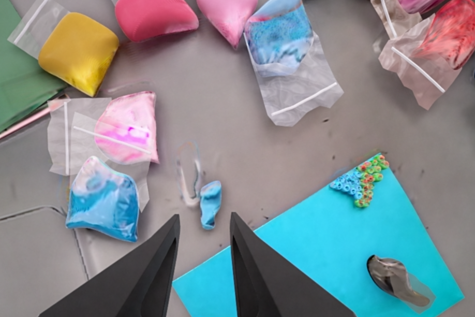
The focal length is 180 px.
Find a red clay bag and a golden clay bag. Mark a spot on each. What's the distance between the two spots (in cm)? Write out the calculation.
Red clay bag: at (439, 61), depth ≈ 14.3 cm
Golden clay bag: at (68, 52), depth ≈ 13.1 cm
Gap across the image ≈ 29.3 cm
Depth gap = 14.3 - 13.1 = 1.2 cm
Total distance = sqrt(gap across the image^2 + depth gap^2) = sqrt(29.3^2 + 1.2^2) = 29.3 cm
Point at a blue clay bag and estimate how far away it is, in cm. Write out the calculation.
Position in the image: (98, 201)
Opposite edges: (104, 233), (113, 126)
Size in pixels = sqrt((113 - 104)^2 + (233 - 126)^2) = 107 px
True size ≈ 8.0 cm
Depth = focal length * true size / size in pixels = 180 * 8.0 / 107 = 13.5 cm
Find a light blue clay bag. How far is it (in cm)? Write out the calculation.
Position in the image: (274, 28)
Opposite edges: (263, 5), (309, 111)
Size in pixels = sqrt((309 - 263)^2 + (111 - 5)^2) = 116 px
True size ≈ 8.6 cm
Depth = focal length * true size / size in pixels = 180 * 8.6 / 116 = 13.3 cm
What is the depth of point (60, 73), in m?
0.13
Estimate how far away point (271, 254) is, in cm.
6.6
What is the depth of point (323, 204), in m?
0.15
